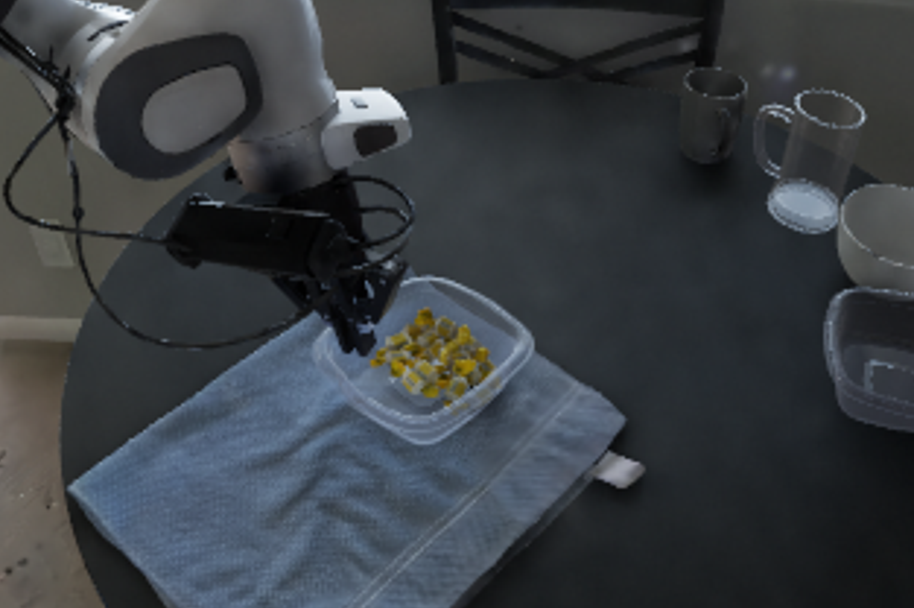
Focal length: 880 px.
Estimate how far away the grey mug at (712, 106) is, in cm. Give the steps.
True span ≈ 13.5 cm
Endpoints: (705, 163), (717, 67)
Span in the image = √((717 − 705)² + (163 − 67)²) = 97 px
Distance = focal length × true span ÷ span in the image = 880 × 13.5 ÷ 97 = 122.5 cm
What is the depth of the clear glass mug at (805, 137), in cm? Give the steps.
True span ≈ 16.9 cm
Endpoints: (782, 222), (818, 90)
Span in the image = √((818 − 782)² + (222 − 90)²) = 137 px
Distance = focal length × true span ÷ span in the image = 880 × 16.9 ÷ 137 = 108.6 cm
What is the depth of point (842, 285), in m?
0.992
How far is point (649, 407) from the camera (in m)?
0.831
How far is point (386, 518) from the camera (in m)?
0.702
